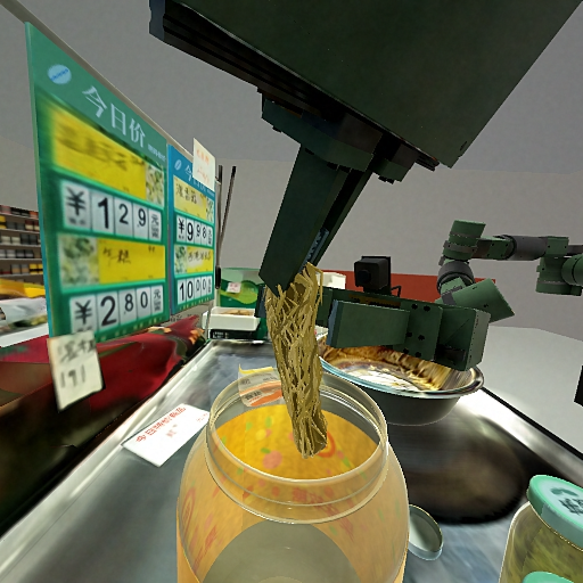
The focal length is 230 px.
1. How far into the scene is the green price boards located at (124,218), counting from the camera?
36.2 centimetres
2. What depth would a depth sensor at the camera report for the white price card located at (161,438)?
41.3 centimetres
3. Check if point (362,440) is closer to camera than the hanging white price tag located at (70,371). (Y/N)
Y
